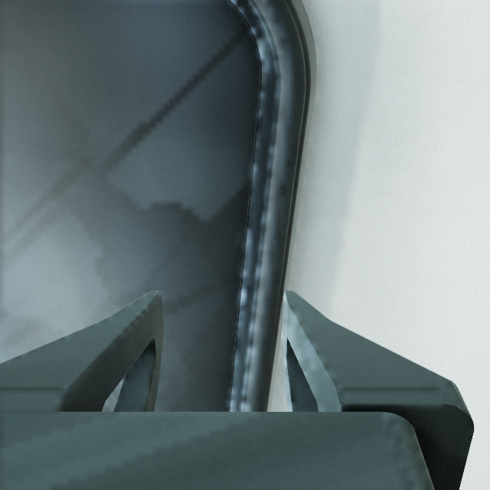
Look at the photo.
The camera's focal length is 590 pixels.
point x=61, y=34 distance to camera - 20 cm
fingertip-to-point x=112, y=225 lateral offset - 5 cm to the left
point x=240, y=239 depth (from camera) - 22 cm
point x=61, y=34 L-R distance from jaws - 6 cm to the left
point x=112, y=225 along-axis offset from the gripper tips - 7 cm
